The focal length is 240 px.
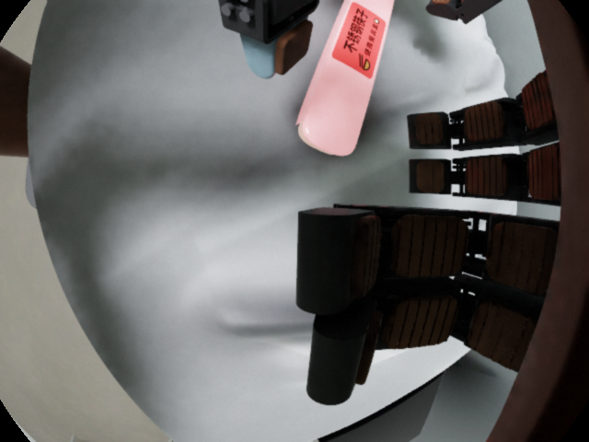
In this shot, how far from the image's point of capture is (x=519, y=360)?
0.121 feet

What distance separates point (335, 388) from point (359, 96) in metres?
0.167

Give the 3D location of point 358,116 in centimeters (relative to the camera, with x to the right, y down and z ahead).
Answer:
(4.4, -7.2, 15.0)

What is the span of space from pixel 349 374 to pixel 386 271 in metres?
0.032

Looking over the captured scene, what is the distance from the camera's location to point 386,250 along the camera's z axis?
6.3cm

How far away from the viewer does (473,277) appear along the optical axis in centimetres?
7.2

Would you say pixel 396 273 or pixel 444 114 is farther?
pixel 444 114

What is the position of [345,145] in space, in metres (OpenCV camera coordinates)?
(0.034, -0.051, 0.150)

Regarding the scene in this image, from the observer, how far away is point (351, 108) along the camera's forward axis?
14.7 cm

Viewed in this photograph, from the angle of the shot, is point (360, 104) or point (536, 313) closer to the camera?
point (536, 313)

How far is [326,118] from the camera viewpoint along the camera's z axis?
0.143m

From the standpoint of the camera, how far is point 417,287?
0.214 feet

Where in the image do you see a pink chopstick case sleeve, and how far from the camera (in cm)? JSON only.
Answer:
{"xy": [342, 64], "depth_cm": 14.0}

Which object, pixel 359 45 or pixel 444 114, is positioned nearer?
pixel 444 114

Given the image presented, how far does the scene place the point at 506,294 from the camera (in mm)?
52

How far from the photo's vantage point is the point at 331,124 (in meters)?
0.145

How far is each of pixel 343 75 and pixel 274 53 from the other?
0.097 m

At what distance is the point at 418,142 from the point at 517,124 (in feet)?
0.190
